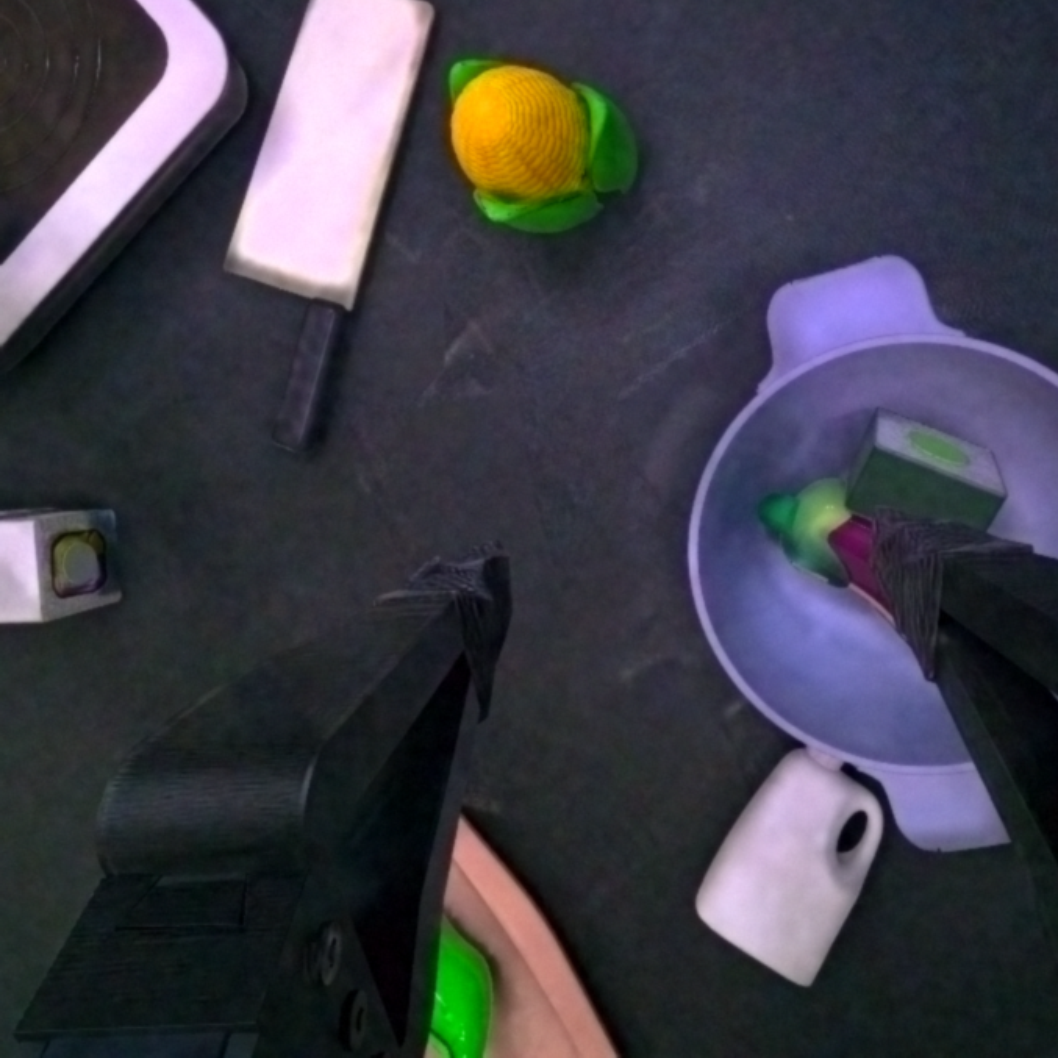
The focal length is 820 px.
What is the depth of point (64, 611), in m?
0.303
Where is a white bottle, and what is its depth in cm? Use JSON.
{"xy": [780, 924], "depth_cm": 25.5}
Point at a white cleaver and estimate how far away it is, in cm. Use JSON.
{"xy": [332, 78], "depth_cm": 29.8}
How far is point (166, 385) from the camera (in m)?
0.322
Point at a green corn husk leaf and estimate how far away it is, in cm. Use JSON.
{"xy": [611, 160], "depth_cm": 24.5}
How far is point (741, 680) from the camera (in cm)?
22.4
